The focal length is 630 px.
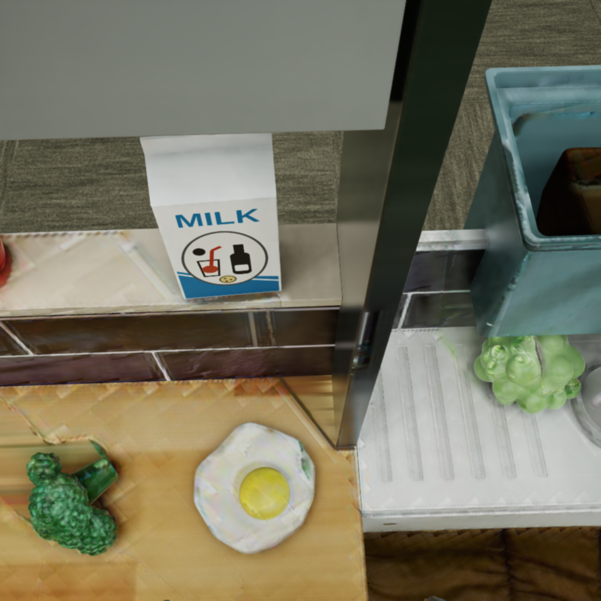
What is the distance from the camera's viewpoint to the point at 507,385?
1.210 feet

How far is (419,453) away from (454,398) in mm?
42

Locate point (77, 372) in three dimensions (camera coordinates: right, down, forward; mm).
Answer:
(-135, 44, 384)

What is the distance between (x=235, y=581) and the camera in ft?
1.142

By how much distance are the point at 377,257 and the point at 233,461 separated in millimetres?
223

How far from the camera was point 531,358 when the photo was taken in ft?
1.180

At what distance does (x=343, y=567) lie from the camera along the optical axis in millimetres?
352

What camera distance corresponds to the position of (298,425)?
1.275ft

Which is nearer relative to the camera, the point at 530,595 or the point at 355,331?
the point at 355,331

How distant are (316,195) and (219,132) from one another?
1.036 meters

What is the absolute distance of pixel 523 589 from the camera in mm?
435

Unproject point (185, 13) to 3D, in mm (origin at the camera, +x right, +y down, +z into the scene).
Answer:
(-20, -50, 111)

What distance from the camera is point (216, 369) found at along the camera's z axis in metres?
0.388

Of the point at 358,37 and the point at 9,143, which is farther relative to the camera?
the point at 9,143

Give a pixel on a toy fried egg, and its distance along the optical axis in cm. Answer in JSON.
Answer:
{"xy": [238, 497], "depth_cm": 36.3}

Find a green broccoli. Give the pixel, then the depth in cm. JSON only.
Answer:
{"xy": [65, 521], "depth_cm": 33.1}

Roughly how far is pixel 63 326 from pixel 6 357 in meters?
0.058

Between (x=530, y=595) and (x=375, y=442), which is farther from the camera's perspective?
(x=530, y=595)

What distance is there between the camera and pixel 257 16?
0.368 feet
